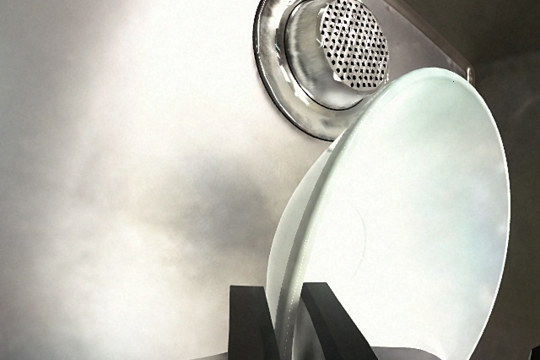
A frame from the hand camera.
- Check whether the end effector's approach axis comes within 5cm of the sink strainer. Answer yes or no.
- no
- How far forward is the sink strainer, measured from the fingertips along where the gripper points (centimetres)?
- The forward distance from the fingertips along the gripper's pointing direction to the sink strainer is 10.0cm.
